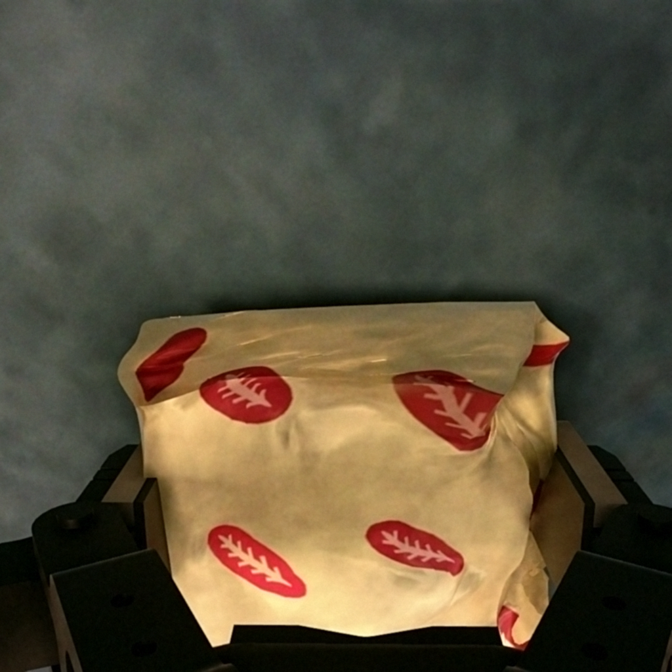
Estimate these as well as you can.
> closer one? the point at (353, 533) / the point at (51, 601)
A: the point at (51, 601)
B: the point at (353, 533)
A
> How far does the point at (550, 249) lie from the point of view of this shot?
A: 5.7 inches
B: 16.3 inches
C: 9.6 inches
A
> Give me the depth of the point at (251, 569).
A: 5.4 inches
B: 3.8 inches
A
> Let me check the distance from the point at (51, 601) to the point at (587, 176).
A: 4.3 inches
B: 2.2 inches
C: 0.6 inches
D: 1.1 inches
A
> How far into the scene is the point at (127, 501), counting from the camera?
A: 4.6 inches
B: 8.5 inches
A
